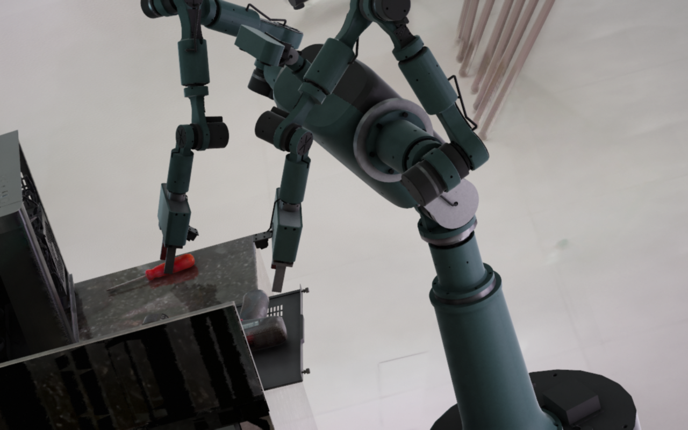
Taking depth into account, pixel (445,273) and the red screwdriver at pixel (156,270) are 0.61 m apart.
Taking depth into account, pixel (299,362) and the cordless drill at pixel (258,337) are 0.10 m apart.
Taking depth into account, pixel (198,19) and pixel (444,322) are 0.84 m apart.
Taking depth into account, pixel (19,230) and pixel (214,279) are 0.51 m apart.
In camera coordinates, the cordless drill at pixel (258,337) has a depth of 4.08 m.
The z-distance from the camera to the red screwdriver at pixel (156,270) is 4.48 m.
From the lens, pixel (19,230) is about 4.05 m away.
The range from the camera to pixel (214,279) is 4.42 m.
